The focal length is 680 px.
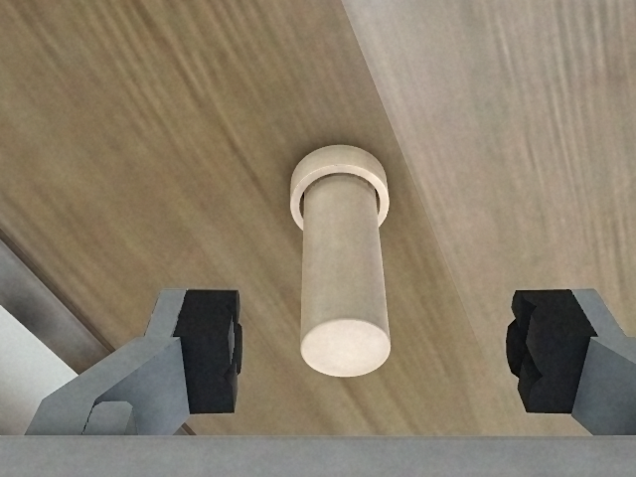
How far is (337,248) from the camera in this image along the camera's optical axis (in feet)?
0.77

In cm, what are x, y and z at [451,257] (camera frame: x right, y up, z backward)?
(6.2, -0.9, -31.4)

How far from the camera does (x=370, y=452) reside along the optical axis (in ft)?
0.27

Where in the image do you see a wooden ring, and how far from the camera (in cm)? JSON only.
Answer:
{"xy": [322, 156], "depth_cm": 26.9}

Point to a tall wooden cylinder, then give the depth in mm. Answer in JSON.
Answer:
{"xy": [328, 335], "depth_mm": 215}

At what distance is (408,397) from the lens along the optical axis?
0.39m

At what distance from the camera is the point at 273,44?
0.24 m

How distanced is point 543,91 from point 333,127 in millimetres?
81

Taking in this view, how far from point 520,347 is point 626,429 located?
24 millimetres

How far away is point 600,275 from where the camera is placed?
0.32 m

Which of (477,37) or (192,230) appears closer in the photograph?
(477,37)

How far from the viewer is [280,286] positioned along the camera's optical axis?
32.6cm

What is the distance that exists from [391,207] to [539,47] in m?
0.09

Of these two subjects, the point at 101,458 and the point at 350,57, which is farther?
the point at 350,57

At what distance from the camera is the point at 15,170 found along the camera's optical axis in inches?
11.03

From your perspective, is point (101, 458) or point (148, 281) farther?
point (148, 281)

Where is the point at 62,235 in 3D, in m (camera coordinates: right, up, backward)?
(-0.114, 0.002, -0.303)

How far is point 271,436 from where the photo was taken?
0.09 m

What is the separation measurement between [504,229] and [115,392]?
0.23 meters
